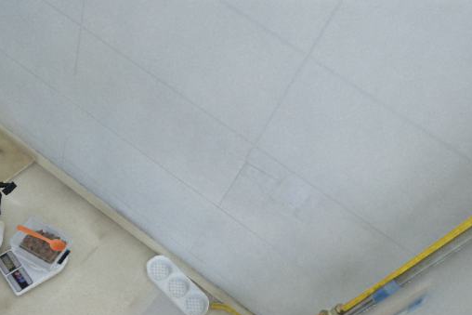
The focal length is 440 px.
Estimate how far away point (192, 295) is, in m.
1.62
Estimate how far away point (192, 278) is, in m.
1.67
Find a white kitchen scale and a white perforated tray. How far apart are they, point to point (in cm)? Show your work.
White kitchen scale: at (20, 275), depth ≈ 145.9 cm
White perforated tray: at (158, 273), depth ≈ 163.3 cm
Gap across the image ≈ 43.5 cm
Depth gap = 163.3 − 145.9 = 17.4 cm
Distance = √(gap across the image² + depth gap²) = √(43.5² + 17.4²) = 46.9 cm
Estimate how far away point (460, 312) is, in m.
0.85
